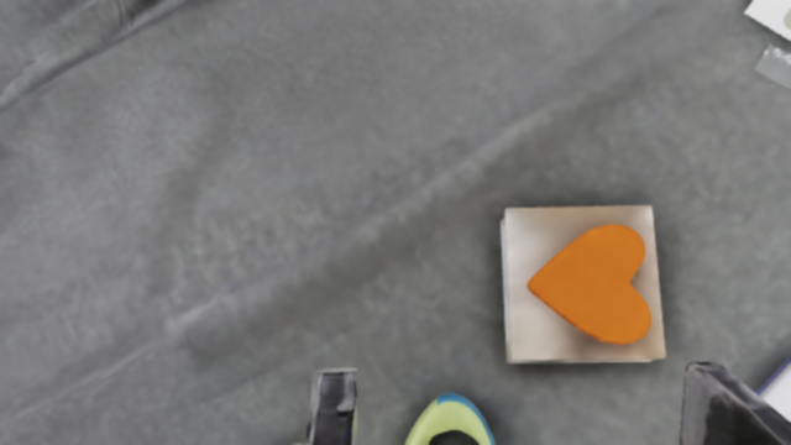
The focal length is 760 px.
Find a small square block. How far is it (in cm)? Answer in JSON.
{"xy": [586, 313], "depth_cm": 24.1}
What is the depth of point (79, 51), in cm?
29.6
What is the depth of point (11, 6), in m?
0.288
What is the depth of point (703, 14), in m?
0.288
